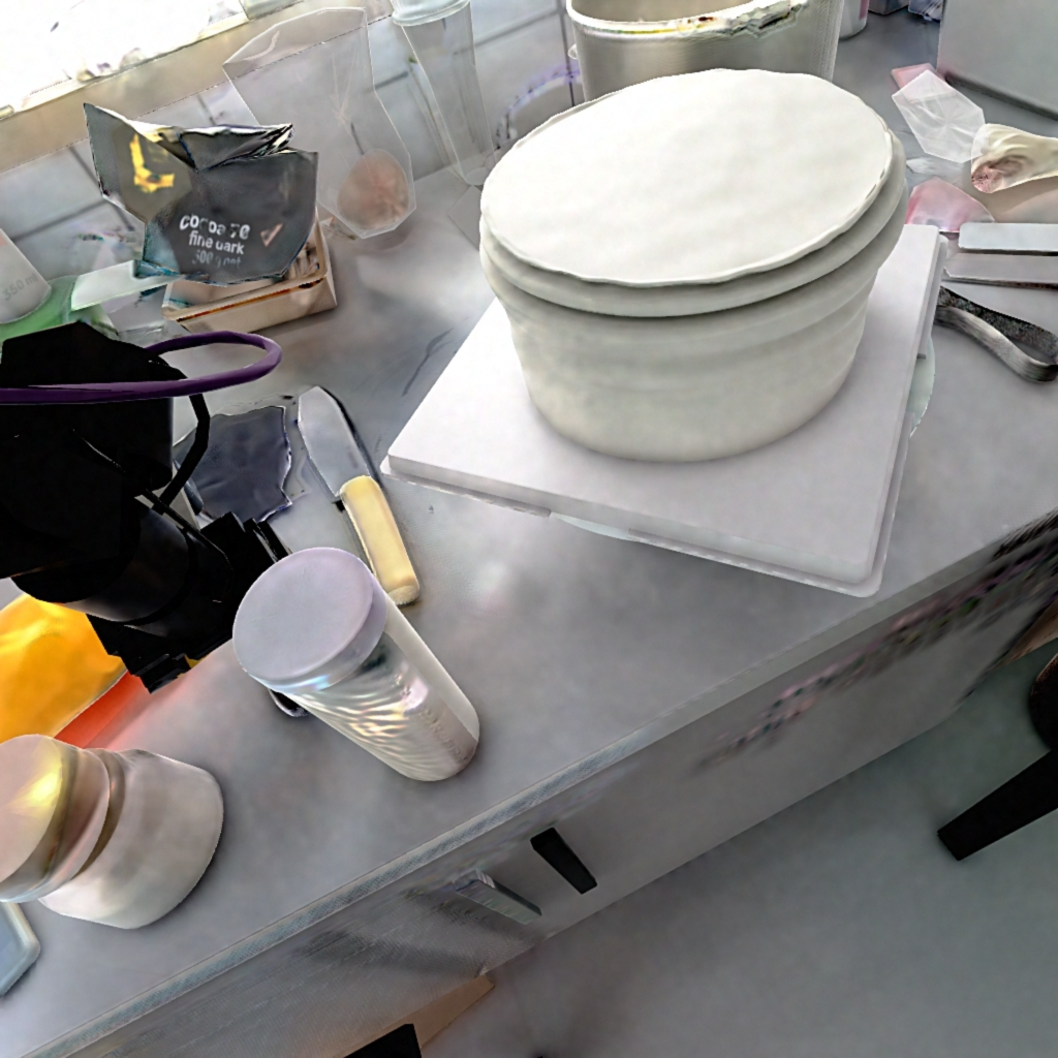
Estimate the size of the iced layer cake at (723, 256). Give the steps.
True size ≈ 19.1 cm
Endpoints: (510, 327), (907, 195)
Apparent size = √((907 - 510)² + (327 - 195)²) = 418 px
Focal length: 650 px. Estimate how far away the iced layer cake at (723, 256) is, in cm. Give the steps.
Depth = focal length · true size / apparent size = 650 · 19.1 / 418 = 29.7 cm
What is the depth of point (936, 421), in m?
0.49
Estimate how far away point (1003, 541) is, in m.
0.43
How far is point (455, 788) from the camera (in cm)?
40.5
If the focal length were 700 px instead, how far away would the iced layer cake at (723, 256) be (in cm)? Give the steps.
Depth = focal length · true size / apparent size = 700 · 19.1 / 418 = 32.0 cm
